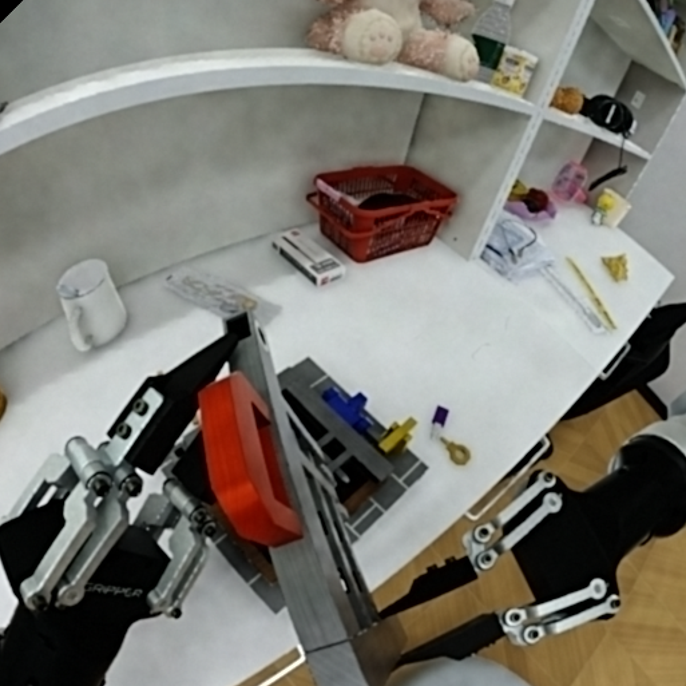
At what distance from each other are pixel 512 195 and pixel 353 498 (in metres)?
0.967

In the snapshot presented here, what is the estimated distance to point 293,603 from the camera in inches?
3.34

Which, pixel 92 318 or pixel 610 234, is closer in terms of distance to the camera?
pixel 92 318

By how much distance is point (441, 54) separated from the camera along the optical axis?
0.364 metres

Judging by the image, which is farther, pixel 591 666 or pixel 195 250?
pixel 591 666

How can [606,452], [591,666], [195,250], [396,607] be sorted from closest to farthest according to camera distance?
[396,607]
[195,250]
[591,666]
[606,452]

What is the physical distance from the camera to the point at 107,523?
0.094 m

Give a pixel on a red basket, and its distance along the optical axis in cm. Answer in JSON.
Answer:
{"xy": [361, 225], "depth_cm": 58.3}

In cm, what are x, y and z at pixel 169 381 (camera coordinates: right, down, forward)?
(-6.4, 1.2, 12.7)

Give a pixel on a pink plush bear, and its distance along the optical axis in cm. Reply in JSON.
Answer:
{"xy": [365, 32], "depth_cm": 30.3}

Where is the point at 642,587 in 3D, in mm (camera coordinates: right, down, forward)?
(1179, 940, 894)

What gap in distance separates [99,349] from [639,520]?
0.614 m

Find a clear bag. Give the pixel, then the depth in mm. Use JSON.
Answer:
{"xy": [515, 233], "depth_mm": 758}

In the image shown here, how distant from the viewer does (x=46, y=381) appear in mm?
419

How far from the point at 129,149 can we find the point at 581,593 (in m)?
0.643

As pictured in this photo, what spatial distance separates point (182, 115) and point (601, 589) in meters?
0.650

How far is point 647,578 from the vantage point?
0.920m

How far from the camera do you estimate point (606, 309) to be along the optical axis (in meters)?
0.719

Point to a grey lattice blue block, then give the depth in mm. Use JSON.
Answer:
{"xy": [338, 431], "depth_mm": 343}

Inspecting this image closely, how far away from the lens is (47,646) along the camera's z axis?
0.241ft

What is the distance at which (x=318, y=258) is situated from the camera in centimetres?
61.4
